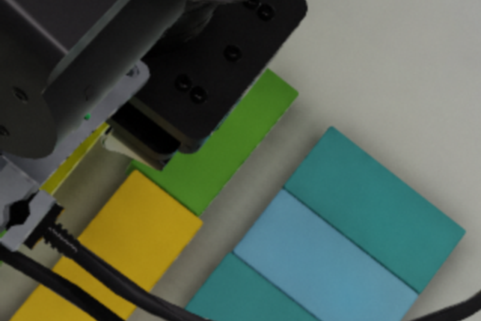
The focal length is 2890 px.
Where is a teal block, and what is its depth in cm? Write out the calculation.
Pixel: (368, 214)
Edges: (304, 158), (443, 262)
Size in the image = √((443 − 304)² + (262 − 158)²) = 174 px
Actual size ≈ 6.2 cm
Distance from the camera = focal length × actual size / size in the image = 2890 × 6.2 / 174 = 103.0 cm
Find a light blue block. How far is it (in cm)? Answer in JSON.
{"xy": [282, 240], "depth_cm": 102.3}
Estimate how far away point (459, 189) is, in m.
1.065
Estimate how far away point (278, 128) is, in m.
1.051
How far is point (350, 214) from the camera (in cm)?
103.4
